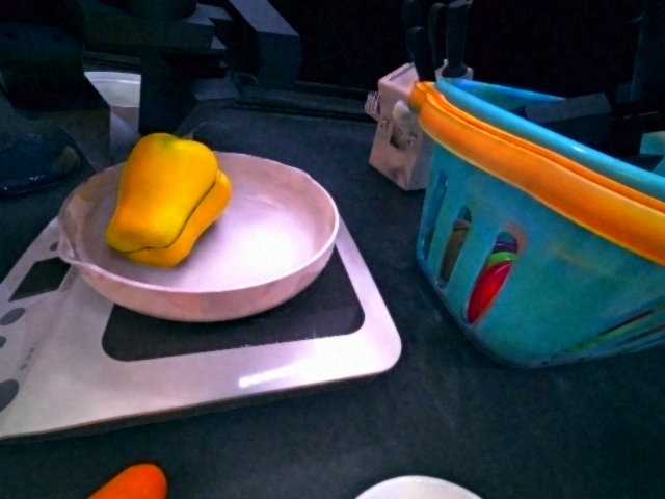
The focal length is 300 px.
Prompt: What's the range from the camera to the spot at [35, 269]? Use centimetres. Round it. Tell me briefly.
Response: Maybe 15 cm.

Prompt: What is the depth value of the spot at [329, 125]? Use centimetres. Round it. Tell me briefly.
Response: That's 50 cm.

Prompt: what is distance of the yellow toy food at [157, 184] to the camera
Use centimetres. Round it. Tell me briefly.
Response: About 13 cm from the camera.

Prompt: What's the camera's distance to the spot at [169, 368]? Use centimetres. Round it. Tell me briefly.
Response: Estimated at 11 cm.

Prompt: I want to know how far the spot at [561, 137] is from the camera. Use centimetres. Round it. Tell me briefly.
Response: About 10 cm.

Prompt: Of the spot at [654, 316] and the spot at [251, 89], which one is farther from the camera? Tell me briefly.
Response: the spot at [251, 89]

